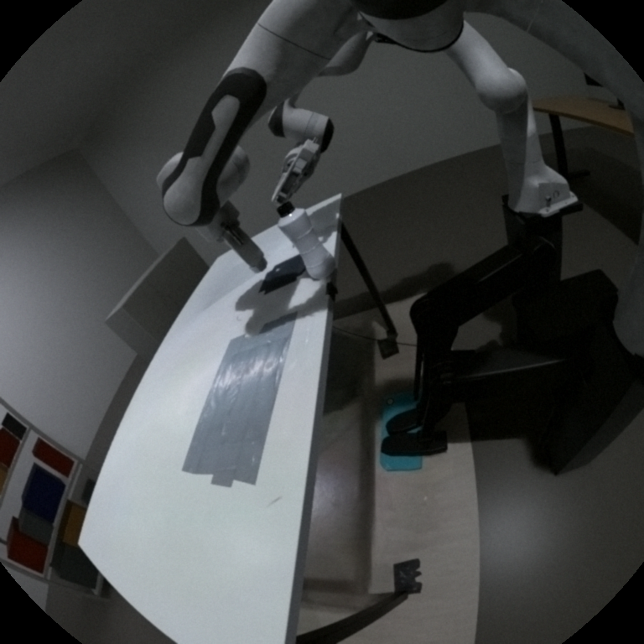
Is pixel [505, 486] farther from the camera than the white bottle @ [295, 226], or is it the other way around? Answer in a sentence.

Ranking pixel [505, 486] and the white bottle @ [295, 226] by depth, the farther comes out as pixel [505, 486].

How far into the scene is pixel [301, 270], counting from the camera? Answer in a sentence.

From the lens, pixel [301, 270] is about 27.2 inches away.

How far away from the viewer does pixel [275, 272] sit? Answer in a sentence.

The range from the camera to pixel [275, 272] is 30.3 inches.

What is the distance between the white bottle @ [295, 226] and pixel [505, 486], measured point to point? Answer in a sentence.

Between the white bottle @ [295, 226] and pixel [505, 486], the distance is 40.0 inches.

